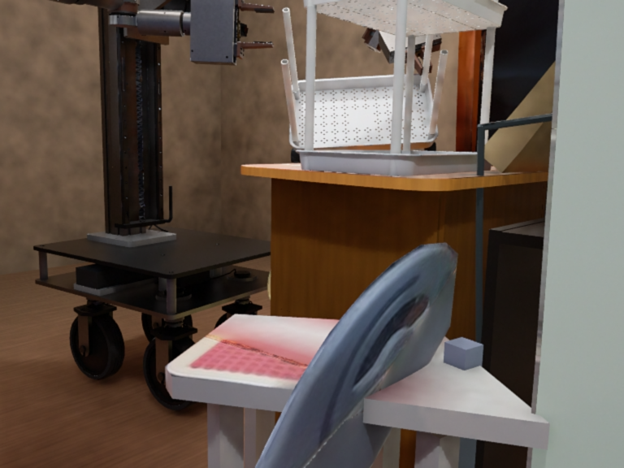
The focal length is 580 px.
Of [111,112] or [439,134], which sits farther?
[439,134]

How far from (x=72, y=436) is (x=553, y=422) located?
1.13 meters

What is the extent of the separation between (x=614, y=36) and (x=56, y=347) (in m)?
1.83

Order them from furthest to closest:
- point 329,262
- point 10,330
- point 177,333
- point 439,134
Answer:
point 439,134, point 10,330, point 177,333, point 329,262

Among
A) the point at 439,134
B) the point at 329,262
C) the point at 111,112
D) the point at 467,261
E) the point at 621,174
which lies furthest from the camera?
the point at 439,134

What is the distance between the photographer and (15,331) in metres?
2.01

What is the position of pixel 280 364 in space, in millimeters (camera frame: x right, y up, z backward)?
(-35, -145, -649)

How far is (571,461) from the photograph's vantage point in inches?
20.29

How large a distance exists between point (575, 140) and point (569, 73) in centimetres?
5.5

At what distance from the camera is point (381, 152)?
1244mm

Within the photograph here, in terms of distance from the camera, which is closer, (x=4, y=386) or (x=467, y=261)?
(x=467, y=261)

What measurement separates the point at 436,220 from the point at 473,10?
1.248 feet

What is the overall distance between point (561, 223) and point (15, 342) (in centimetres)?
186.8

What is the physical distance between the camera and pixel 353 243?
41.60 inches

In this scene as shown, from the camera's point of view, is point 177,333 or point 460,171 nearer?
point 460,171

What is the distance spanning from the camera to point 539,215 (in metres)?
1.22

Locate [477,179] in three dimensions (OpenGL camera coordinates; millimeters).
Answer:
(267, 89, -940)

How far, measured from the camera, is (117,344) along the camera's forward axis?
154.1 cm

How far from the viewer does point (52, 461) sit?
121.3 centimetres

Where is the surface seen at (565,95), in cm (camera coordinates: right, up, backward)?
(20.8, 11.3, -47.7)

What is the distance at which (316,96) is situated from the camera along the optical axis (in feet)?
5.14

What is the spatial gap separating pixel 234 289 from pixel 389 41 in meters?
0.76

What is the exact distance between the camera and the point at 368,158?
0.93 meters
